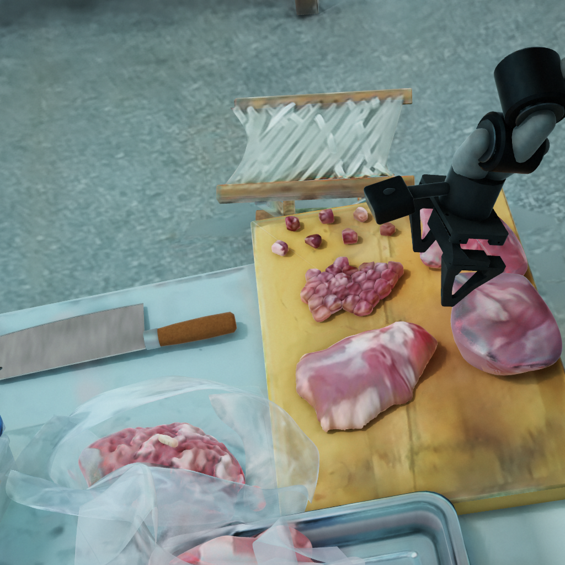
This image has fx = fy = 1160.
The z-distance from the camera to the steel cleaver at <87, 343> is 1.4 m.
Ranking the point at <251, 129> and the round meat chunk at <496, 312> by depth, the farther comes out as the point at <251, 129>.
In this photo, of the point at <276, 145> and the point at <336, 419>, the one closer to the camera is the point at <336, 419>.
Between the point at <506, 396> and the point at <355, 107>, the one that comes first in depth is the point at <506, 396>.
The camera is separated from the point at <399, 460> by 1.2 m.
